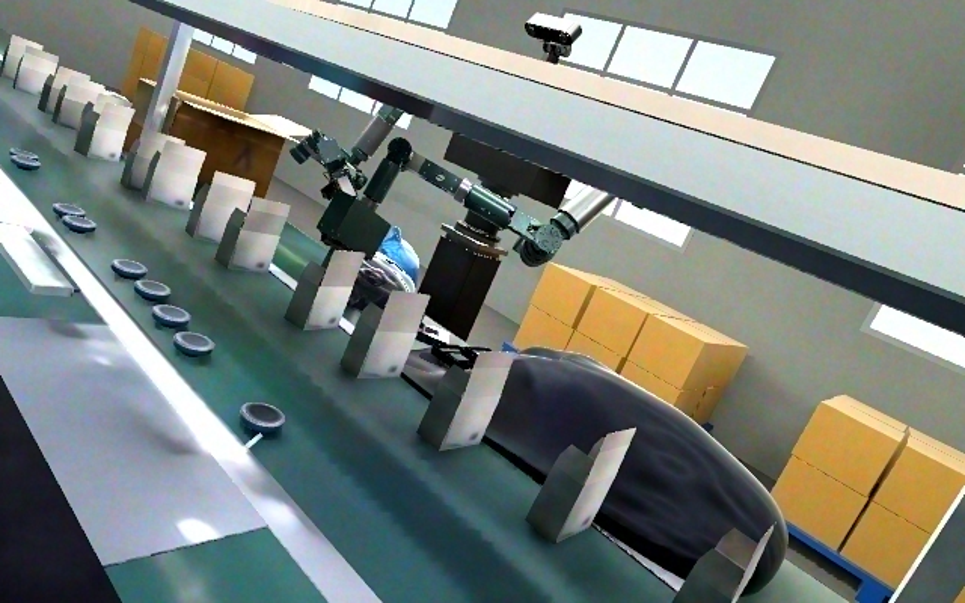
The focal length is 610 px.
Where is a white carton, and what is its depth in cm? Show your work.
Location: (97, 146)
Endpoints: (94, 157), (112, 104)
Size in the image = sqrt((112 - 94)^2 + (157 - 104)^2) = 56 px
Actual size: about 15.8 cm
Depth = focal length * actual size / size in the image = 610 * 15.8 / 56 = 172.1 cm
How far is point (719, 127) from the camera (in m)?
0.411
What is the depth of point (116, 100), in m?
1.803
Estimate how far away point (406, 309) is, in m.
1.035
